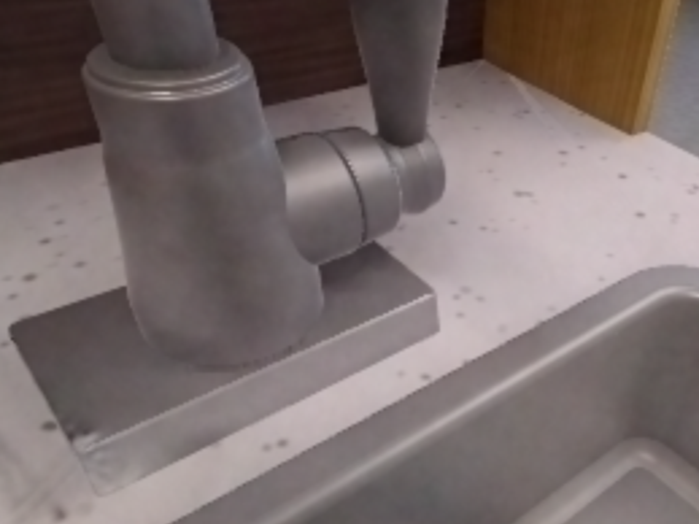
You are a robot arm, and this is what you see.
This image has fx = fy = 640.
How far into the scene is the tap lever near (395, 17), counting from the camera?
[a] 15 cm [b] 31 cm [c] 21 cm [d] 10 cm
a
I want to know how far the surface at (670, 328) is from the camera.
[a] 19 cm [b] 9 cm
a
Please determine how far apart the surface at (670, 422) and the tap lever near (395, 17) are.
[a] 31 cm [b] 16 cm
b
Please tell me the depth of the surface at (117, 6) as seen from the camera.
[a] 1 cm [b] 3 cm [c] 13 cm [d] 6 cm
c
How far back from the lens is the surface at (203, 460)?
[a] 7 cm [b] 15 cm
b
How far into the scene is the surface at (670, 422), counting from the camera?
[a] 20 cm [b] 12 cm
a
